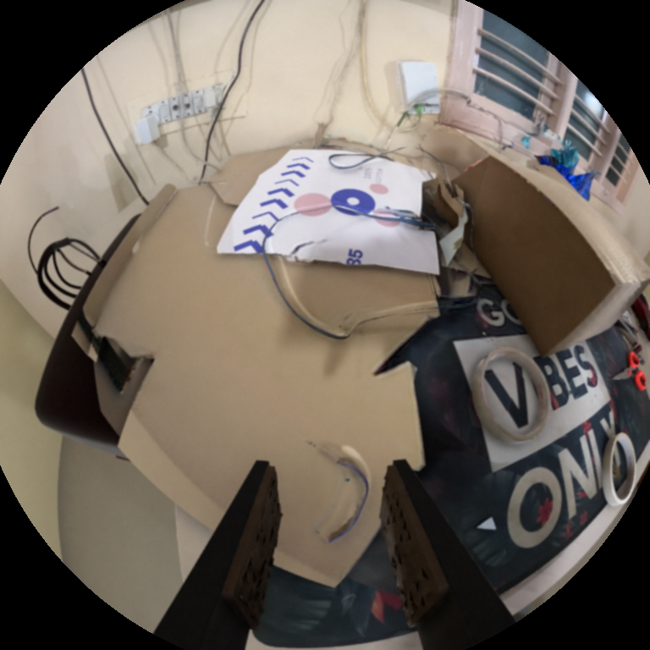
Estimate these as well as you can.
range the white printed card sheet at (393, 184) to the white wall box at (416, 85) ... 28.7 cm
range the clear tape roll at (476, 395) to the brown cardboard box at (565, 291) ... 13.0 cm
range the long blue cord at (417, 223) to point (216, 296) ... 23.2 cm
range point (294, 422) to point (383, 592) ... 13.5 cm
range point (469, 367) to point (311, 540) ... 17.3 cm
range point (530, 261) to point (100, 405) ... 42.8 cm
